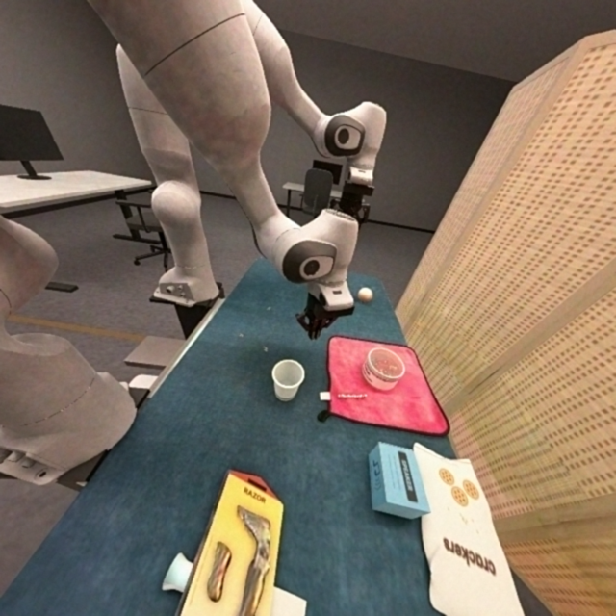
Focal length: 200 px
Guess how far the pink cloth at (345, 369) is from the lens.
0.611 m.
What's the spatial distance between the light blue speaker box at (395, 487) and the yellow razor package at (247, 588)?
0.258 m.
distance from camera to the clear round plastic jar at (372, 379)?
0.564 m.
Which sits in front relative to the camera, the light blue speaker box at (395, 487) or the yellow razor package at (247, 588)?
The yellow razor package.
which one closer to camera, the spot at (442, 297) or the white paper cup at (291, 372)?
The white paper cup at (291, 372).
